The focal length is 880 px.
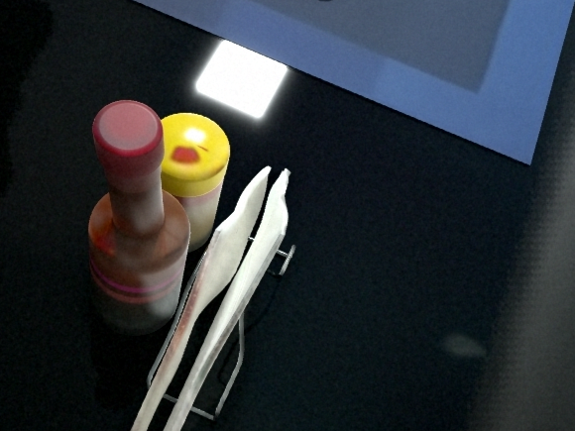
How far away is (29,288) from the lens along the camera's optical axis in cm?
47.2

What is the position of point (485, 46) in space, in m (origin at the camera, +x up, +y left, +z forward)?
(0.119, -0.139, 0.620)

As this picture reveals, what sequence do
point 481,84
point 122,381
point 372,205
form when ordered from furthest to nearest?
point 481,84
point 372,205
point 122,381

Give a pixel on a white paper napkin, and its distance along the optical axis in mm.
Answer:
(222,264), 449 mm

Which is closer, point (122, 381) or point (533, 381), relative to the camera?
point (122, 381)

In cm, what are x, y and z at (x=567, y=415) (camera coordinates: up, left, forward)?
(-11.2, -15.6, 49.3)

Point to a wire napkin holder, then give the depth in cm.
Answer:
(165, 345), 44.7 cm

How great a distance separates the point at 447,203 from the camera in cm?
54.9

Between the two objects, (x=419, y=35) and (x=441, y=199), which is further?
(x=419, y=35)

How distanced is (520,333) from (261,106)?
211 millimetres

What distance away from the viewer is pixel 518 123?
59.0 centimetres

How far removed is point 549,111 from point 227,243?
0.28 meters

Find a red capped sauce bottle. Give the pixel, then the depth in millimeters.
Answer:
[126,269], 399 millimeters

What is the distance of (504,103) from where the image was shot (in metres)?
0.60

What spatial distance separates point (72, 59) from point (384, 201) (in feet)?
0.70

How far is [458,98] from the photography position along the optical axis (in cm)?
59.1

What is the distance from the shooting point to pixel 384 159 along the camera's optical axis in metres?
0.56

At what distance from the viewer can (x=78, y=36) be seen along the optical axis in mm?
561

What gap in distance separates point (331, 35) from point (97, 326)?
0.848 feet

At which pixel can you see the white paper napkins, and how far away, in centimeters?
(266, 235), 44.0 centimeters

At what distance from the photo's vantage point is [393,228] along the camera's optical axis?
0.53 m
